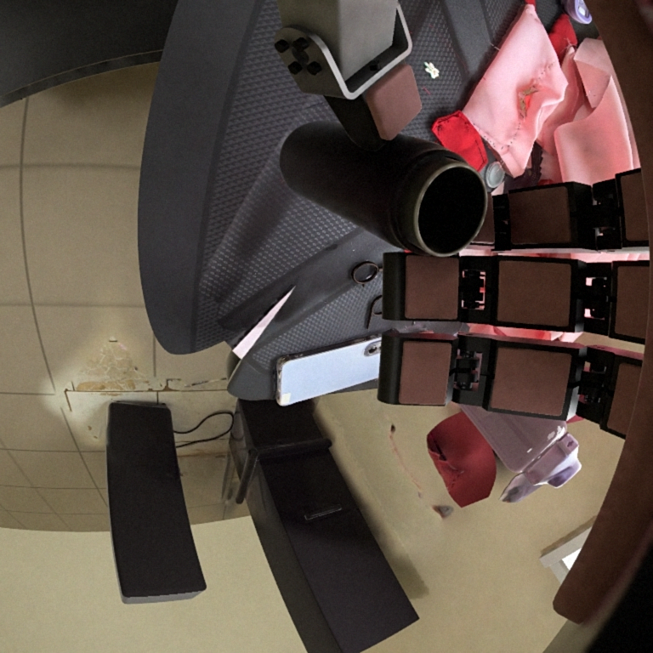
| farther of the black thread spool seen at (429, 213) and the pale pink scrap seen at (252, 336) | the pale pink scrap |
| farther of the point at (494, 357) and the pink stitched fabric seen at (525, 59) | the pink stitched fabric seen at (525, 59) |
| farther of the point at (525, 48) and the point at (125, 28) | the point at (125, 28) |
